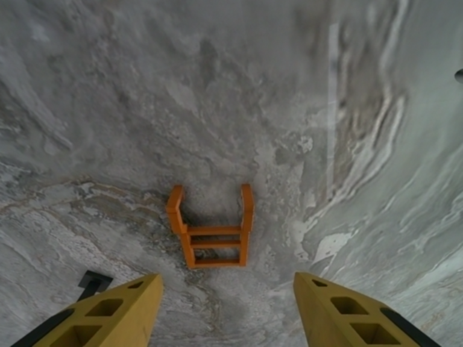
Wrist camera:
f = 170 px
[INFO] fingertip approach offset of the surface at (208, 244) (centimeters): 1.9
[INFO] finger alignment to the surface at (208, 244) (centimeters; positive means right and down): -1.3, -0.5
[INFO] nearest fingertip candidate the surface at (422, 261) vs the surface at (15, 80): surface at (15, 80)
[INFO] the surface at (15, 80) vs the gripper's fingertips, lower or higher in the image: higher
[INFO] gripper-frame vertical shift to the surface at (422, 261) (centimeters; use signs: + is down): 2.9
